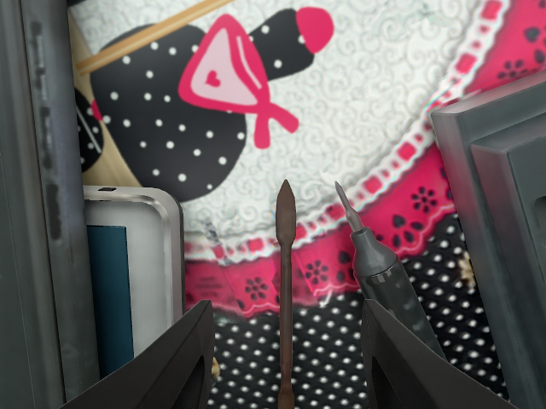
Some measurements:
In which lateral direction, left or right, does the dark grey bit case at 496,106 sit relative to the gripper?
Right.
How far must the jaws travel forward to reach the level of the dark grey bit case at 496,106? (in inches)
1.2 in.
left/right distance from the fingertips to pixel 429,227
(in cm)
5.3 cm to the right.
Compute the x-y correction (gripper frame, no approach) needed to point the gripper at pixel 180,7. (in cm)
3.7 cm to the left and 7.8 cm up.
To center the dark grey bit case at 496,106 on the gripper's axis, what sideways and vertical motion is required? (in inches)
2.3 in to the right and 2.1 in up.
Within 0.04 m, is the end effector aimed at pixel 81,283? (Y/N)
N.
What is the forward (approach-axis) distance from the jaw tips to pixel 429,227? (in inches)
1.8 in.
